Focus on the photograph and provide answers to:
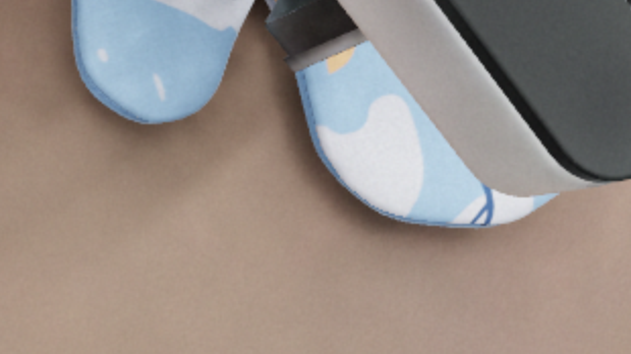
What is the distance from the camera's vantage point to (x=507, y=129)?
286 millimetres

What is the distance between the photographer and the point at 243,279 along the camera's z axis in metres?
0.491

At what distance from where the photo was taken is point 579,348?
1.803ft

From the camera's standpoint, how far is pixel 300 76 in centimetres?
50.3

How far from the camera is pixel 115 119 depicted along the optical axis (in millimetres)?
479

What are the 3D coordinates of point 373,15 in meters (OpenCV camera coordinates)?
(0.010, -0.027, 0.291)

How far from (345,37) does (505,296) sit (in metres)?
0.128

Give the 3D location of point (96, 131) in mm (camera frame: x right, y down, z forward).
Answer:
(-60, -12, 475)

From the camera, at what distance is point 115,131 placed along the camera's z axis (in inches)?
18.82

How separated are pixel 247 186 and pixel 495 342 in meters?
0.095

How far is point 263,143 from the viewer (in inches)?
19.79

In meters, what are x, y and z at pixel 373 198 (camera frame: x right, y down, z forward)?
(0.017, 0.006, 0.502)

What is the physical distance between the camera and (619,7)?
285 mm

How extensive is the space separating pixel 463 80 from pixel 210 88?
202mm

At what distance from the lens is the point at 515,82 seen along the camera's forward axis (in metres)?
0.276
